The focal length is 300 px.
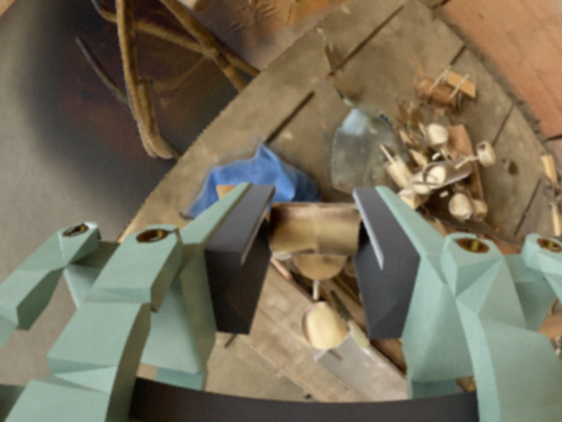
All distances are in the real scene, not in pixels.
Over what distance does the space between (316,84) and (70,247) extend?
0.296m

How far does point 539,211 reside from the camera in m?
0.325

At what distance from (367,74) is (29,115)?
1.564 meters

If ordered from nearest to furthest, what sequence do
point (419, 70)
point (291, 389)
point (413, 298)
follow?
point (413, 298) → point (291, 389) → point (419, 70)

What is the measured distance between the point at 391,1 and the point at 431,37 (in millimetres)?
72

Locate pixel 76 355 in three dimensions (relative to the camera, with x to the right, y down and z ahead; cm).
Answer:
(-2.0, 1.4, 2.1)

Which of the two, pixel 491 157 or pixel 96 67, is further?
pixel 96 67

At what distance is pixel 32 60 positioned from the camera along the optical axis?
1.044 metres

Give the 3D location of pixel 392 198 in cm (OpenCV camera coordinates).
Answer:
(3.3, -0.4, 8.3)

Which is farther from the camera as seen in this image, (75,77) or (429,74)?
(75,77)

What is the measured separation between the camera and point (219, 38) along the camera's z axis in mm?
1143

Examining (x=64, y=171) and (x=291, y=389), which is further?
(x=64, y=171)

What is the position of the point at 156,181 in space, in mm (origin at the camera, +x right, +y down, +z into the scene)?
(-495, -119, 1107)

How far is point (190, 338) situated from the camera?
4.9 cm

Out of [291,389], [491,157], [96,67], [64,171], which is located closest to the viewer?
[491,157]

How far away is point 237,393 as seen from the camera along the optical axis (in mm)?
278

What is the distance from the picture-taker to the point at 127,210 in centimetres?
109.3

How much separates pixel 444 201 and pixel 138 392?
349mm

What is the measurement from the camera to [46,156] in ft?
3.460

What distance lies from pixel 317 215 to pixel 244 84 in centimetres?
53.8

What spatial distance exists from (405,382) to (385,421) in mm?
278

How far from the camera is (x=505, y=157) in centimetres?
31.6

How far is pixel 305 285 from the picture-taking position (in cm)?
28.8
